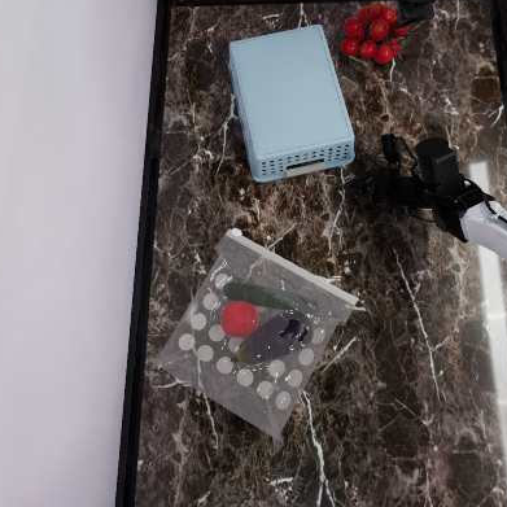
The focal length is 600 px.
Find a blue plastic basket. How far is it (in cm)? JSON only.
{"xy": [304, 113], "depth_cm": 115.4}
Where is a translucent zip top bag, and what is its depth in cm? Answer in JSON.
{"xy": [232, 370], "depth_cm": 100.5}
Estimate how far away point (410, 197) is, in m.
1.065
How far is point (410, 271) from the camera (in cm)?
112.2
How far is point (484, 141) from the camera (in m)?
1.204
